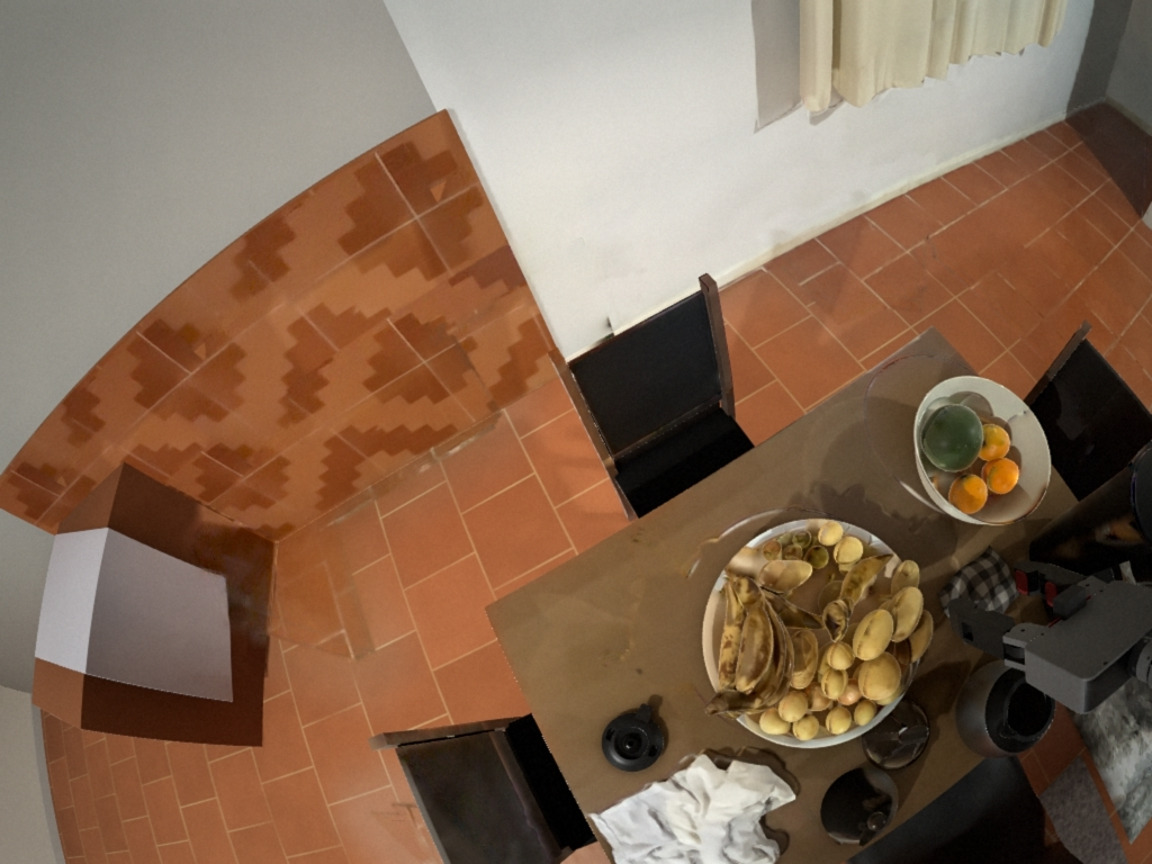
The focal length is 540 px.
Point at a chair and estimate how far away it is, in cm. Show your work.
Pixel: (663, 408)
Opposite edges: (588, 436), (731, 367)
Size in pixels = √((731 − 588)² + (436 − 367)²) = 159 px
Actual size ≈ 31.8 cm
Distance from the camera = focal length × actual size ÷ size in pixels = 540 × 31.8 ÷ 159 = 108.0 cm
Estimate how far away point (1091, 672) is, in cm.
30.1
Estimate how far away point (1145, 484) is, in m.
0.379
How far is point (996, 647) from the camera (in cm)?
46.5
